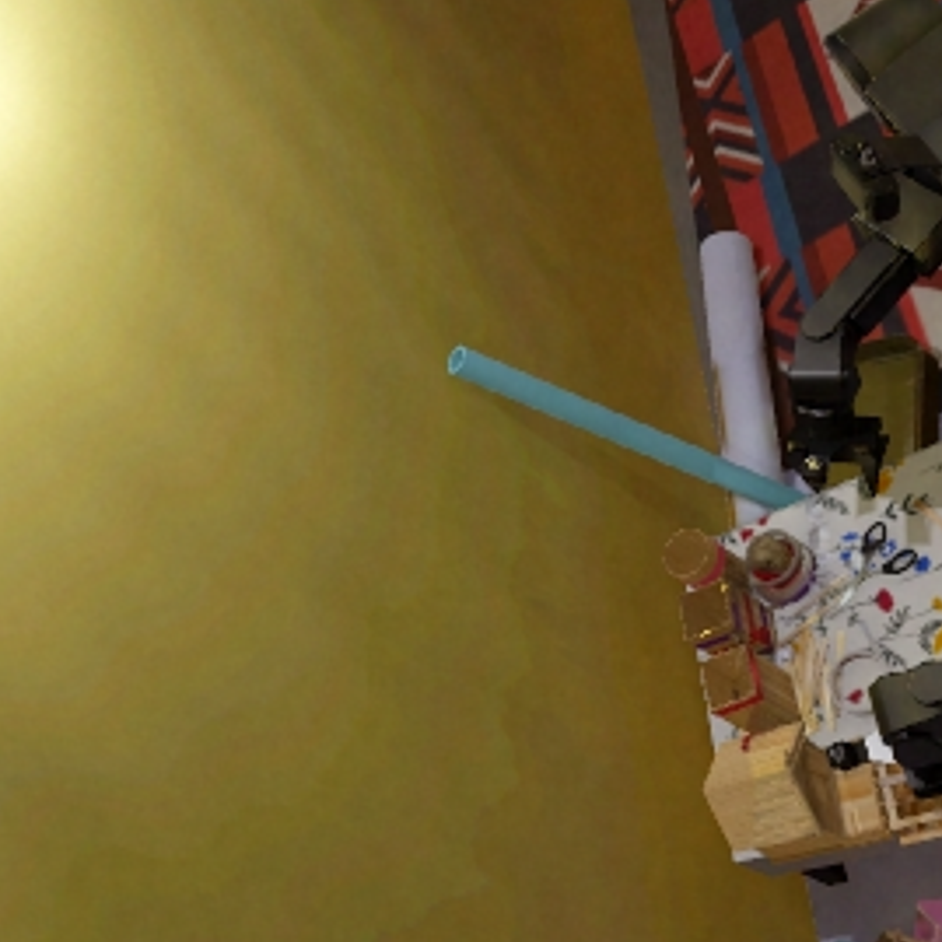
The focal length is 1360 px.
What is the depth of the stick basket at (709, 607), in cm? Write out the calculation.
True span ≈ 12.1 cm
Edges: (683, 618), (773, 618)
Span in pixels = 773 - 683 = 90 px
Distance = focal length × true span / span in pixels = 1360 × 12.1 / 90 = 182.8 cm
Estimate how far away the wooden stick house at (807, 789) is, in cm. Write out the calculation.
True span ≈ 19.9 cm
Edges: (714, 816), (878, 770)
Span in pixels = √((878 - 714)² + (816 - 770)²) = 170 px
Distance = focal length × true span / span in pixels = 1360 × 19.9 / 170 = 159.2 cm
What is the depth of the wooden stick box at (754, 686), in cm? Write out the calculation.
True span ≈ 11.8 cm
Edges: (707, 700), (791, 677)
Span in pixels = √((791 - 707)² + (700 - 677)²) = 87 px
Distance = focal length × true span / span in pixels = 1360 × 11.8 / 87 = 184.5 cm
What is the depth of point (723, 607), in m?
1.87
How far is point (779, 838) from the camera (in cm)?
160.9
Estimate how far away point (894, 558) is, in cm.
175.2
